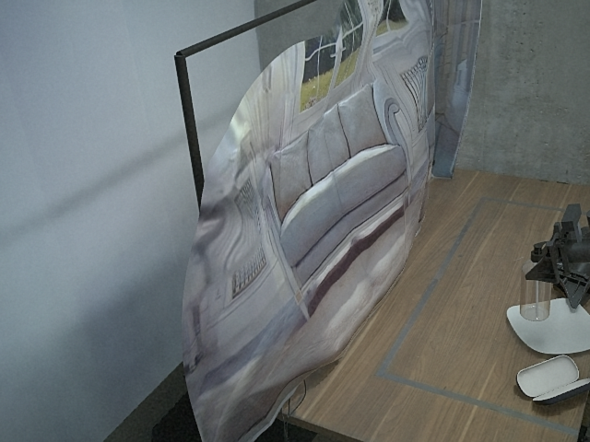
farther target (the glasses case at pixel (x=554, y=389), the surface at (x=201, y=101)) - The surface at (x=201, y=101)
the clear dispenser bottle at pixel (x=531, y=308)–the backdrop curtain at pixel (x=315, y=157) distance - 0.6 metres
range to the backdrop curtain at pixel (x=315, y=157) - 1.6 metres
